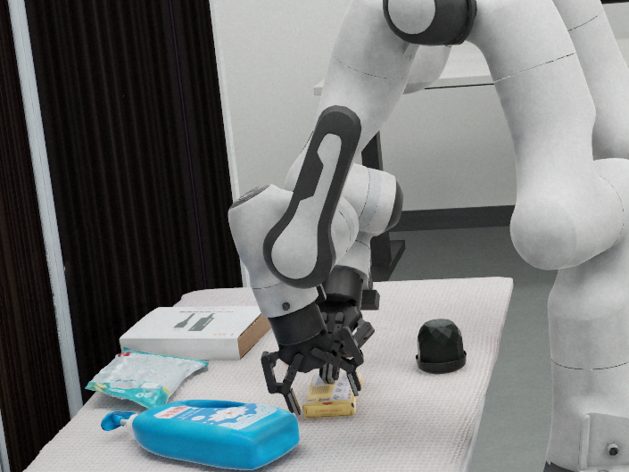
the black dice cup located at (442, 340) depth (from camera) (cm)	246
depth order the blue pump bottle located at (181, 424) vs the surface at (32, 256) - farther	surface at (32, 256)
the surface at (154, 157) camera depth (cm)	321
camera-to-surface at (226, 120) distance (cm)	333
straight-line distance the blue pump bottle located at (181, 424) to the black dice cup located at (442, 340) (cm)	47
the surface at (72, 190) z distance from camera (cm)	307
